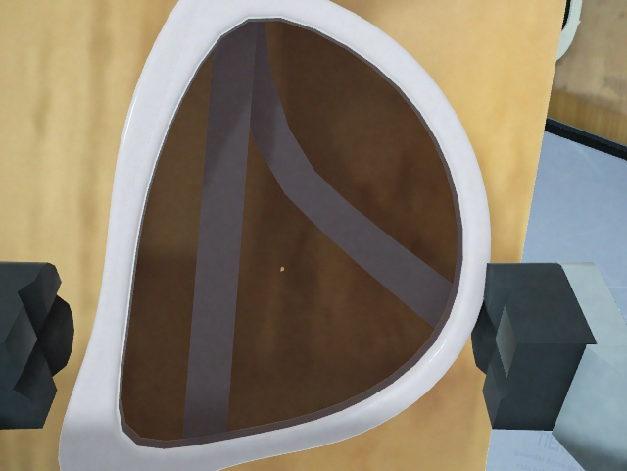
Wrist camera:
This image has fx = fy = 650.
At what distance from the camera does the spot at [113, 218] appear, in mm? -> Roughly 84 mm from the viewpoint.
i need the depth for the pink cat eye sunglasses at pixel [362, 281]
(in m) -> Its depth is about 0.091 m.
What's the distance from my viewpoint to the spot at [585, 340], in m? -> Depth: 0.078 m.
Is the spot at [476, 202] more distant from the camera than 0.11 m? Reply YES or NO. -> NO.
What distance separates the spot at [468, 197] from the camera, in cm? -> It's about 8.9 cm away.
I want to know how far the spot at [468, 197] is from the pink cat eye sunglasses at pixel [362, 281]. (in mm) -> Roughly 19 mm in a straight line.
